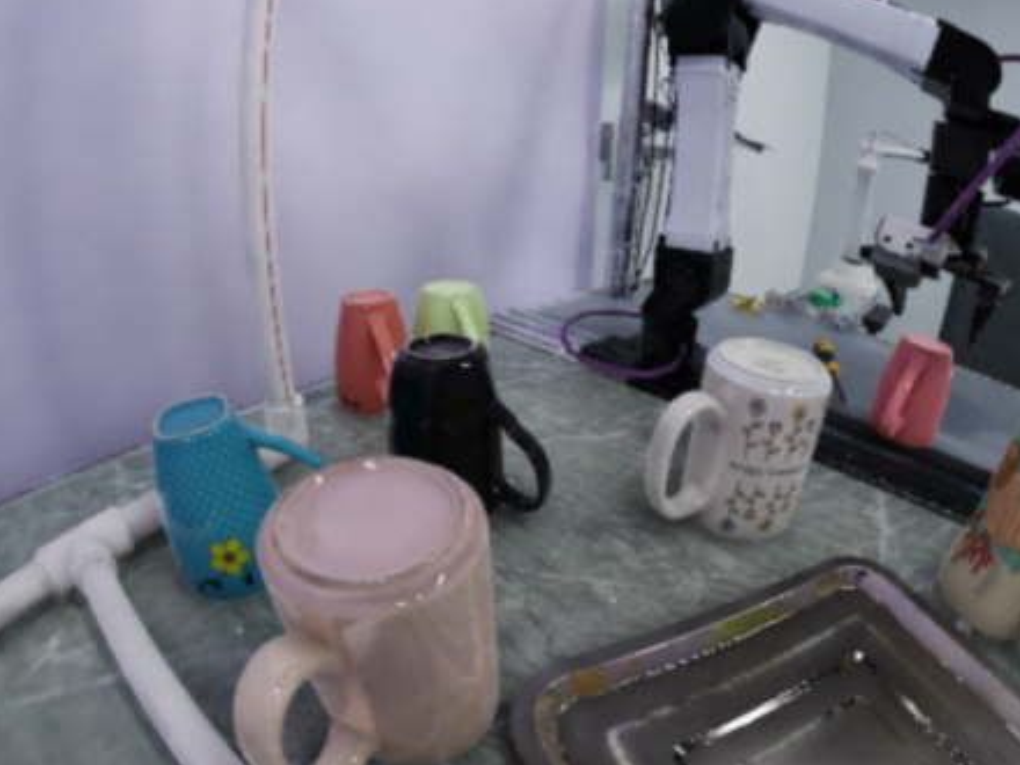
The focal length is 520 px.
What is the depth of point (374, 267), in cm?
58.9
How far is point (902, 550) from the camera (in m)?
0.33
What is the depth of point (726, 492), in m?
0.33
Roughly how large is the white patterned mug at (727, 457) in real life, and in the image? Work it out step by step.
True size: about 14.0 cm
Endpoints: (704, 528), (767, 340)
Apparent size = sqrt((767 - 704)^2 + (528 - 340)^2) = 198 px
